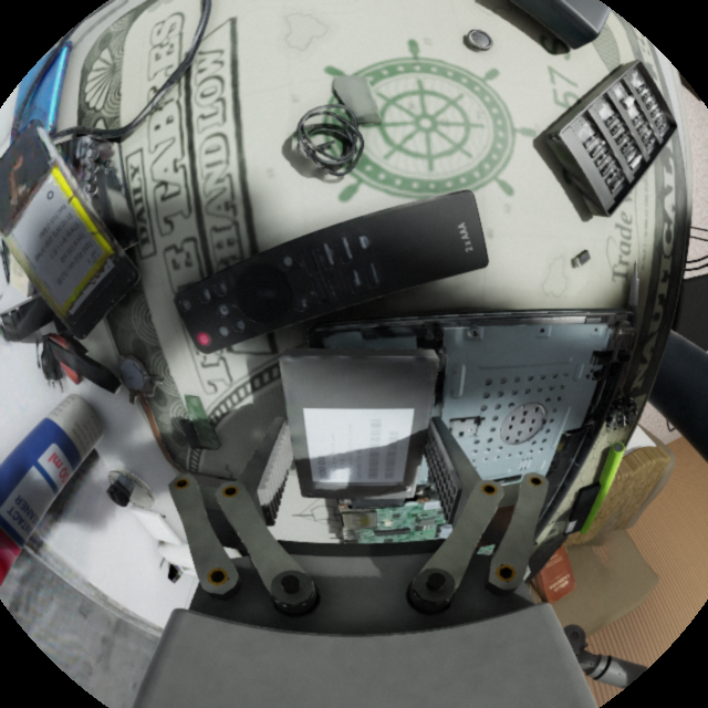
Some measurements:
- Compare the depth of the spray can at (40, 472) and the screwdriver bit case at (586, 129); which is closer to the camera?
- The screwdriver bit case.
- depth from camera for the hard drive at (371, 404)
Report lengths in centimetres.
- 13.6 cm.
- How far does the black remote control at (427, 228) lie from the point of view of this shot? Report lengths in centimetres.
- 13.3 cm.
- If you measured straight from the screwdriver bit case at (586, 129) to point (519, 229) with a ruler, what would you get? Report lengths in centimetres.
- 9.1 cm.
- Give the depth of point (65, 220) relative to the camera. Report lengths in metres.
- 0.110 m.
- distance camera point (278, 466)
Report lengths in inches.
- 4.7 in.
